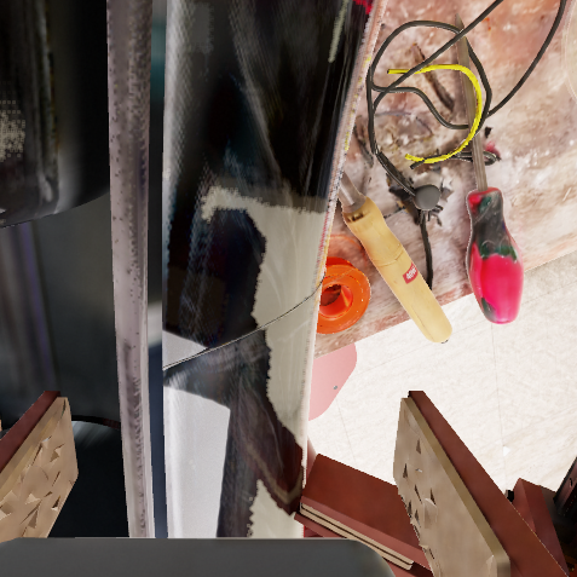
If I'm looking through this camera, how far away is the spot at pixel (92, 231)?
17.1 centimetres
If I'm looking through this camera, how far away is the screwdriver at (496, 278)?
29.9 centimetres
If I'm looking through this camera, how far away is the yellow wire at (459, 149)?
27.1 centimetres
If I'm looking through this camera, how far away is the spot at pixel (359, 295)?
28.8 centimetres
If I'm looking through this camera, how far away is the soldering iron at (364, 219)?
26.0 centimetres
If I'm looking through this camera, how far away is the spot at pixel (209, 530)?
11.9 centimetres
